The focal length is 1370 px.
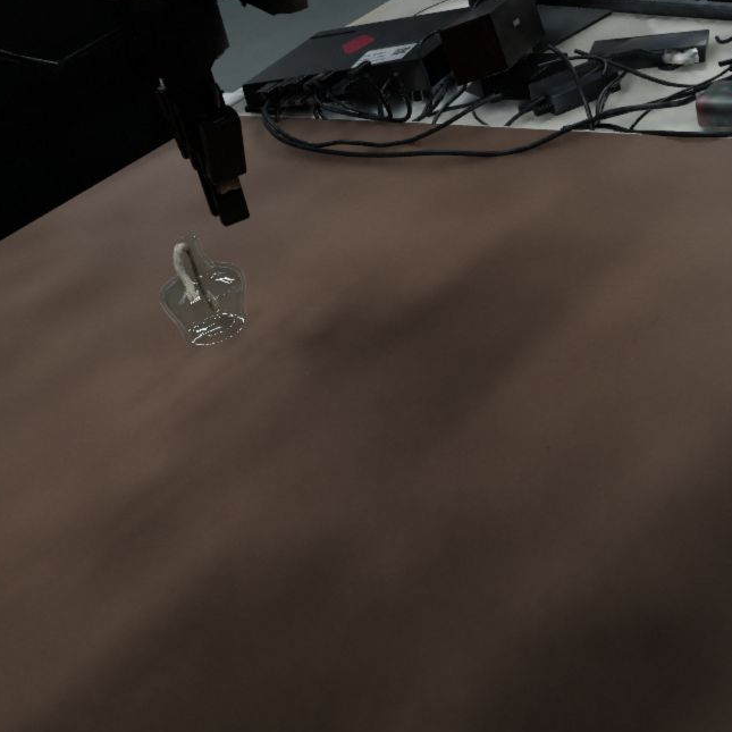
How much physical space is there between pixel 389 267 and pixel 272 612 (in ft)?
1.55

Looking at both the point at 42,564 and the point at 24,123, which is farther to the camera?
the point at 24,123

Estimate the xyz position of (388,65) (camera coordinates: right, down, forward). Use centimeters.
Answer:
(2.7, -35.9, 162.5)

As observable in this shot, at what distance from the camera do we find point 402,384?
1067 millimetres

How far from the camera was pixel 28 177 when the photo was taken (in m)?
1.66

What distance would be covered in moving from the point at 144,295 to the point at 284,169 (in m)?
0.29

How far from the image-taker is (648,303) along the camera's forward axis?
3.546ft

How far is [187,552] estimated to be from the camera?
3.087 ft

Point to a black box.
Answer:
[553,90]

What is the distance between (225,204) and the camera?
1.04 metres

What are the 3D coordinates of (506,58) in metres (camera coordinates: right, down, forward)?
(0.156, -0.341, 1.511)

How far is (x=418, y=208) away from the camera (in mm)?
1359

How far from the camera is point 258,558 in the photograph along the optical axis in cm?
91.4

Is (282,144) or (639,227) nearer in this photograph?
(639,227)

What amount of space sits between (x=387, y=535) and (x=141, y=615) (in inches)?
6.65

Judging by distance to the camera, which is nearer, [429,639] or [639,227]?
[429,639]

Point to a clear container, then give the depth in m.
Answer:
[203,304], 1.174 m

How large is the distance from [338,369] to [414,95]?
639 millimetres

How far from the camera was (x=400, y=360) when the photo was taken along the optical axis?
3.610ft
